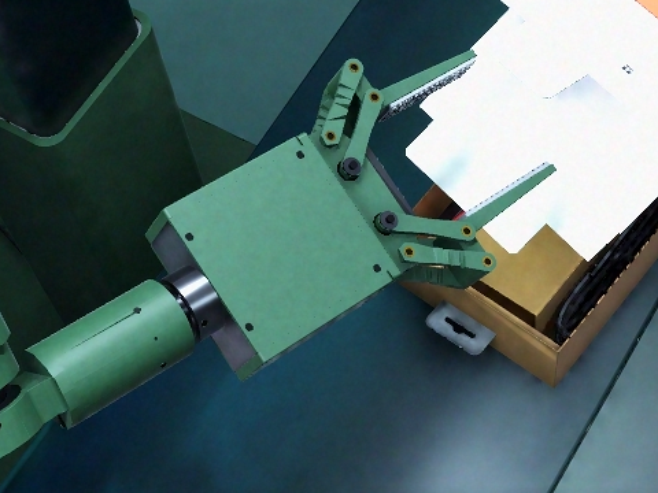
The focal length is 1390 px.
distance from the brown cardboard box seen at (473, 315) to the point at (374, 10) is roughly 0.331 m
Checking the point at (332, 93) against the brown cardboard box seen at (473, 315), the one with less depth is the point at (332, 93).
Given the point at (374, 10) and the point at (224, 252), the farther one from the lens is the point at (374, 10).
From the camera's viewpoint, the farther of the point at (373, 144) and the point at (255, 182) is the point at (373, 144).
From the viewpoint of this photo, the point at (169, 129) is 1.227 m away.
The camera sees the point at (422, 318) at a depth of 1.086 m.
